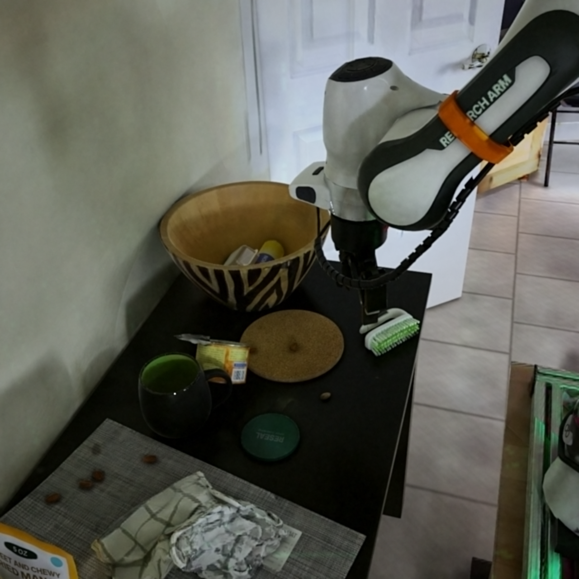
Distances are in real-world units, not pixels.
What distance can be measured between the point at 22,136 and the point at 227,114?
0.67m

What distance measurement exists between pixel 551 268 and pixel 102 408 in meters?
2.01

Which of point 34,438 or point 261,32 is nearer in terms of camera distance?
point 34,438

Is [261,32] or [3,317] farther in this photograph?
[261,32]

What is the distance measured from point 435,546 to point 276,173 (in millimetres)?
1050

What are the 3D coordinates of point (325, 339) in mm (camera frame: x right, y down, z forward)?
(62, 87, 1145)

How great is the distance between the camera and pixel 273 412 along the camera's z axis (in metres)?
1.02

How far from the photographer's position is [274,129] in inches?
67.46

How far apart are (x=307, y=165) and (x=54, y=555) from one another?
1.35 m

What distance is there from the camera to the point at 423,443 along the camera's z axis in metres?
1.89

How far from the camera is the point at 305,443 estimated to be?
974 millimetres

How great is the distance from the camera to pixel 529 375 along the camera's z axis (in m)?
1.08

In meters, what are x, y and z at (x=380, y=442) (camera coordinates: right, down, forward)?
(0.134, 0.226, 0.968)

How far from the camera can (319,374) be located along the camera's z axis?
108.3cm

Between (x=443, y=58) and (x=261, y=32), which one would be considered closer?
(x=261, y=32)

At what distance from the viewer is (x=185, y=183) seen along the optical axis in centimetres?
130.8

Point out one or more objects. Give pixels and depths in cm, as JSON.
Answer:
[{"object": "dark cup", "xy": [161, 397], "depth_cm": 91.9}, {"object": "white green scrub brush", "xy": [400, 330], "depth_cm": 115.1}, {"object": "round brown cork trivet", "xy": [325, 340], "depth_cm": 114.2}, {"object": "checked white cloth", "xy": [192, 543], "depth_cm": 74.5}, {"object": "green plastic lid", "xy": [262, 445], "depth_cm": 96.4}]

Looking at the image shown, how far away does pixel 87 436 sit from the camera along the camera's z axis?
3.297 ft
